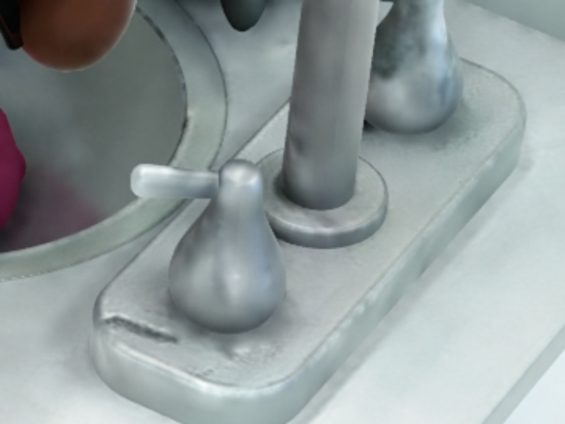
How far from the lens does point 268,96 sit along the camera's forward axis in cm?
111.2

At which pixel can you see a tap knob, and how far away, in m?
[217,293], 1.001 m

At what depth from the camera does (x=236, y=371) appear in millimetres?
1001

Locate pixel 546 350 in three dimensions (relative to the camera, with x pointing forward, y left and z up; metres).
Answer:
(1.043, -0.068, -0.036)

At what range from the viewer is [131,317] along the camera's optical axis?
1.01 meters

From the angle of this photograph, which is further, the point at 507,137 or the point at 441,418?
the point at 507,137

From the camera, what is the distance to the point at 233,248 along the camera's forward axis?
3.271 ft

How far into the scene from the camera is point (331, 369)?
1022 millimetres

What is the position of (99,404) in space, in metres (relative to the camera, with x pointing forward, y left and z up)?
(1.010, 0.046, -0.048)

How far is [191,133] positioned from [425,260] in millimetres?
81

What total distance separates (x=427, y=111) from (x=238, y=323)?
0.10 metres

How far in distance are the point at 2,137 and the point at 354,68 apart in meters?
0.14

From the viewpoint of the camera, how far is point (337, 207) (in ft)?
3.42

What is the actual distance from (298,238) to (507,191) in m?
0.08

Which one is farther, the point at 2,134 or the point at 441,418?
the point at 2,134

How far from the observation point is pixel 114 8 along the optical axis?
1048 mm

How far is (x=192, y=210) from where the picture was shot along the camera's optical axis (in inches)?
41.23
